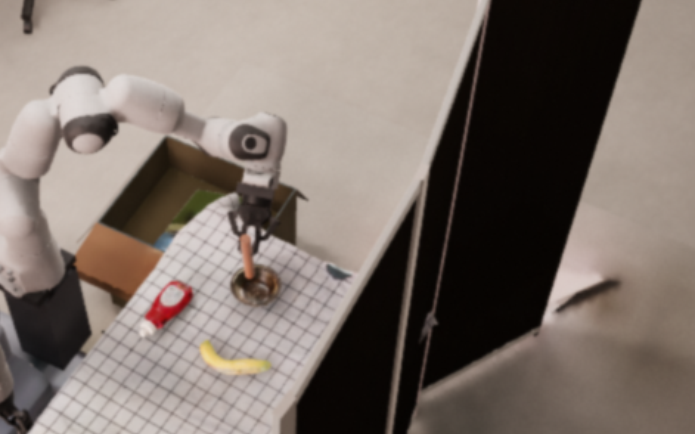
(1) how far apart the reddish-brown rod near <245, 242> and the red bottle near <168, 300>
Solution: 0.32 m
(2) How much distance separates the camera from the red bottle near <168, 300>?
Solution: 3.17 m
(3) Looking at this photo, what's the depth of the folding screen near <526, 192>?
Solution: 3.29 m
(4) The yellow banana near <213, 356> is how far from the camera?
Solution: 3.11 m
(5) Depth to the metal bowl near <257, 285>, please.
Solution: 3.27 m
